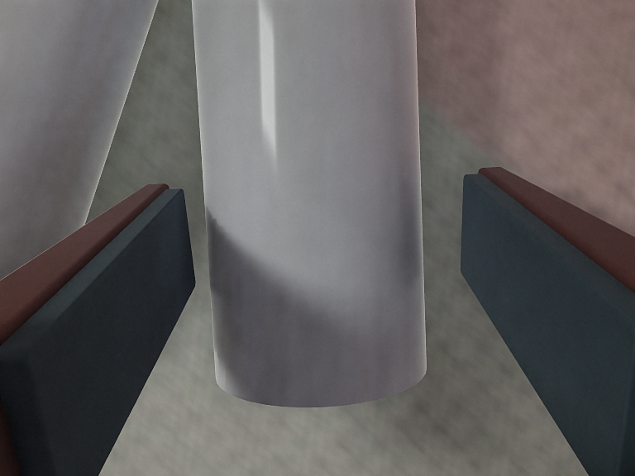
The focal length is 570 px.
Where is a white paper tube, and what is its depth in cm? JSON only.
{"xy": [263, 80], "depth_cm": 8.7}
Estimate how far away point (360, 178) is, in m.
0.089
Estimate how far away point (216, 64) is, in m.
0.092
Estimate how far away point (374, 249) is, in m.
0.091
